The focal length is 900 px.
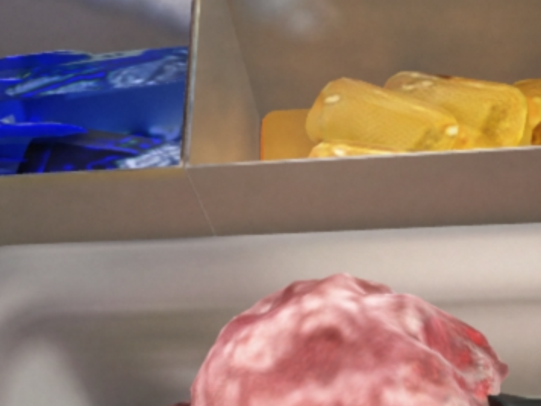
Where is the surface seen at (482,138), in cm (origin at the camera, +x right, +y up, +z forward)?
(9.3, 2.8, 39.2)

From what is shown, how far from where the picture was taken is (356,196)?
0.308m

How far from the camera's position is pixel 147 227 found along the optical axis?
1.091 ft

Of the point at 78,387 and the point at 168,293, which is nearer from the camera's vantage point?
the point at 168,293

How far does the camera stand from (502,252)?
1.058 ft

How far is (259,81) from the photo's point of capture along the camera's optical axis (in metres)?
0.429

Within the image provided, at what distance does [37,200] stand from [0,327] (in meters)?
0.073

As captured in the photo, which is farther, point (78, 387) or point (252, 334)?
point (78, 387)

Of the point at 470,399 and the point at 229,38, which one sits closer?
the point at 470,399

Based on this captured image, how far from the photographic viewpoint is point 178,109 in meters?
0.384

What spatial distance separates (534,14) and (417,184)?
0.417 ft

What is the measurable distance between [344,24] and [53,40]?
129 millimetres

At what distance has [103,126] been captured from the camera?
1.263ft

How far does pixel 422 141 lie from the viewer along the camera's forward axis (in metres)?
0.388

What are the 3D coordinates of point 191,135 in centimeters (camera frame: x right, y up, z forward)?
(-2.6, 2.2, 30.0)

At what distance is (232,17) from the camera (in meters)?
0.389
